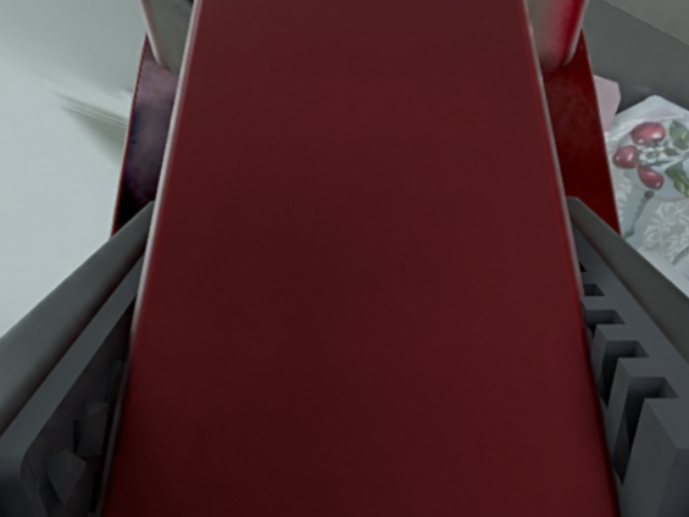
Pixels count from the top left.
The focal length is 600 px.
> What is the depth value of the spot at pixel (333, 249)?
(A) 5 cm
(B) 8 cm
(A) 5 cm
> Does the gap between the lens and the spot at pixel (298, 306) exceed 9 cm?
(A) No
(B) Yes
(A) No
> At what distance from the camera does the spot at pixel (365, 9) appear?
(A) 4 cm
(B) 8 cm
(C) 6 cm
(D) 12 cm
(C) 6 cm
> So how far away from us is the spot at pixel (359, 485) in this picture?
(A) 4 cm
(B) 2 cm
(A) 4 cm
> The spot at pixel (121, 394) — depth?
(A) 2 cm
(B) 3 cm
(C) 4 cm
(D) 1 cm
(C) 4 cm
